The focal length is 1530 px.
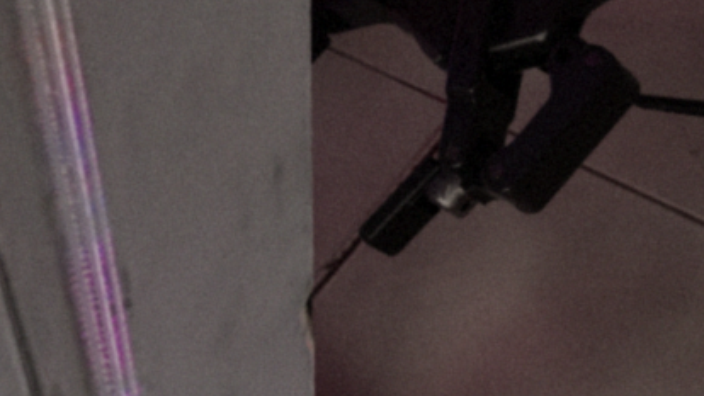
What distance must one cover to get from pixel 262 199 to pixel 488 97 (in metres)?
0.091

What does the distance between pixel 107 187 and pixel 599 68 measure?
0.167m

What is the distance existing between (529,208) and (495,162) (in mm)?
23

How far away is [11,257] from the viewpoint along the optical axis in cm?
52.0

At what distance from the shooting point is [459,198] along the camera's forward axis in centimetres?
52.6

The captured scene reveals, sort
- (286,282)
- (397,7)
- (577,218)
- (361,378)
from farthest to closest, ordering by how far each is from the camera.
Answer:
(577,218) → (361,378) → (286,282) → (397,7)

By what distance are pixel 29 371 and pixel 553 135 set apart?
0.215 m

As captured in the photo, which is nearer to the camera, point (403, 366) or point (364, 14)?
point (364, 14)

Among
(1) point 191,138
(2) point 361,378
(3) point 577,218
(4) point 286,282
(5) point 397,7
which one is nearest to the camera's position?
(1) point 191,138

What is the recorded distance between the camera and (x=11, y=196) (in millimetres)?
500

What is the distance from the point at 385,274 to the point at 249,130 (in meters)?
0.473

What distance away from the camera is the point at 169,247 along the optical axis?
0.545 metres

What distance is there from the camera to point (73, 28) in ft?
1.467

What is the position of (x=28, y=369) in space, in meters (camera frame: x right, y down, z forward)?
(-0.121, 0.064, 0.566)

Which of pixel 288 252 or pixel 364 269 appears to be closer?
pixel 288 252

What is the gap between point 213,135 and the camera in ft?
1.694

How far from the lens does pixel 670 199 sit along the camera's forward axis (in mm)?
1033

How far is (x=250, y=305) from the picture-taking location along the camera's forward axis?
0.600 m

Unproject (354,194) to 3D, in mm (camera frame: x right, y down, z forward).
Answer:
(2, -2, 1032)

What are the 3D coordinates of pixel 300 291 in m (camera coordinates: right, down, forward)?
(-0.021, 0.038, 0.613)

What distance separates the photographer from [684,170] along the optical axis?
104.9 cm

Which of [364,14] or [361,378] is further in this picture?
[361,378]

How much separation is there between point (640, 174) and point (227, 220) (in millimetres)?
550
